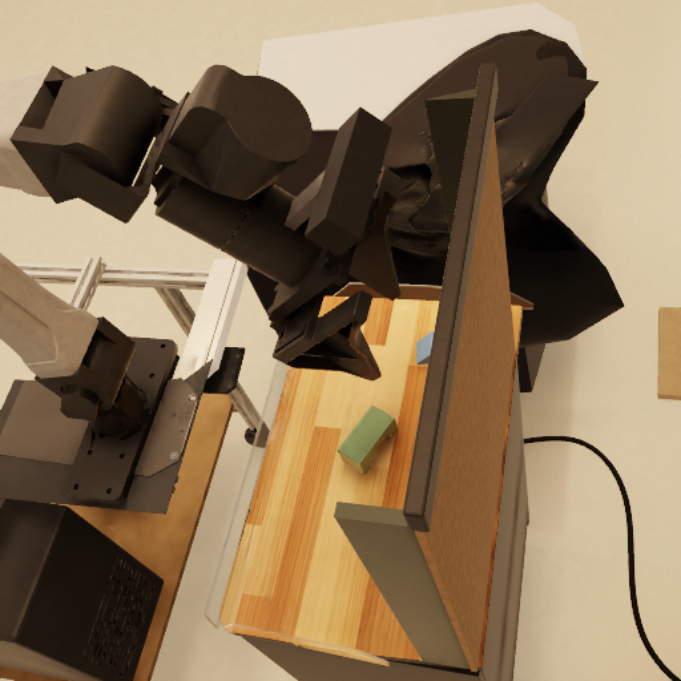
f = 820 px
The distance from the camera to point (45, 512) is 97 centimeters.
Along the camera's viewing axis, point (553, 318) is 121 centimeters out.
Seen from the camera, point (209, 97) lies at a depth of 45 centimeters.
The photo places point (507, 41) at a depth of 119 centimeters.
